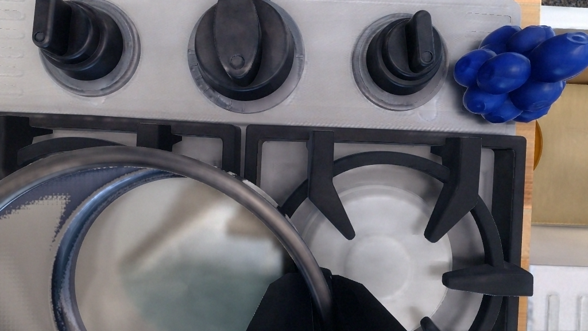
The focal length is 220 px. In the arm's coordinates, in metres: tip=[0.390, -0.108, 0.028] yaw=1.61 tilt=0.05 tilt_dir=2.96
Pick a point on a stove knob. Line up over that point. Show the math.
Stove knob: at (94, 40)
Going straight down, the gripper lands at: (307, 253)
Error right in the picture ~ -0.097 m
Error up in the picture ~ 0.100 m
Picture right, in the arm's axes = (cos(yaw), sin(yaw)) = (cos(1.61), sin(1.61)) = (-0.039, 0.999)
Picture up, in the arm's axes = (-sin(yaw), cos(yaw)) = (-0.999, -0.039)
Move = error right * picture right + error up * picture up = -0.097 * (-0.039, 0.999) + 0.100 * (-0.999, -0.039) = (-0.096, -0.101) m
Goal = tip + move = (0.390, -0.108) + (-0.096, -0.101) = (0.294, -0.209) m
Length of the move = sqrt((-0.096)**2 + (-0.101)**2) = 0.139 m
Lined up before moving (within 0.02 m)? 0.139 >= 0.02, so no
